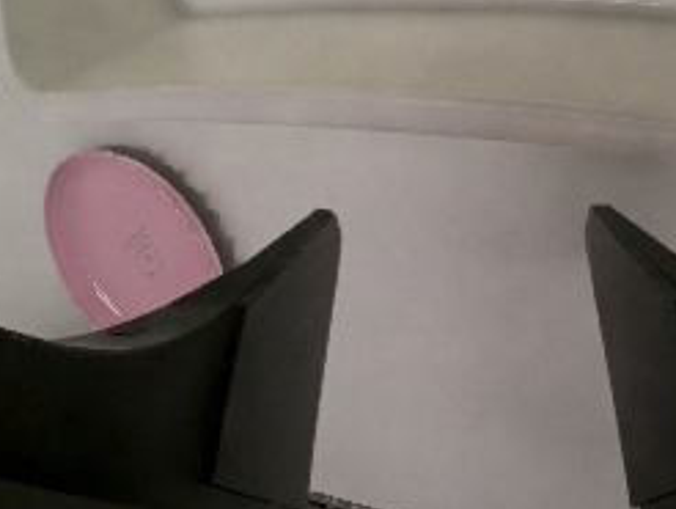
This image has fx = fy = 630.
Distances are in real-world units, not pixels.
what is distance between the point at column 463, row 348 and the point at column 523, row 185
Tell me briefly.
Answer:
0.127 metres
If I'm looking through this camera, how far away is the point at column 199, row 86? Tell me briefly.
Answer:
Close to 0.249 metres.
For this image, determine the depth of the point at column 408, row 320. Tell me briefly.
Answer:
It's 0.422 metres away.
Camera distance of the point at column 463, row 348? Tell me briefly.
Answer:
Approximately 0.413 metres.
